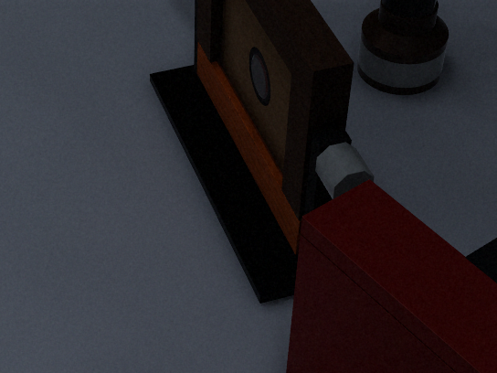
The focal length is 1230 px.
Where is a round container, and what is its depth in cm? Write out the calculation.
Location: (402, 63)
Edge pixels: (359, 47), (446, 47)
Apparent size = 446 − 359 = 87 px
Actual size ≈ 5.2 cm
Depth = focal length × actual size / apparent size = 1230 × 5.2 / 87 = 73.5 cm
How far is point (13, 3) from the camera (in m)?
0.826
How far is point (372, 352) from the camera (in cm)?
51.0
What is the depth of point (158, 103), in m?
0.749
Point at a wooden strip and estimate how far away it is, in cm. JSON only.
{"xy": [224, 96], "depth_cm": 70.3}
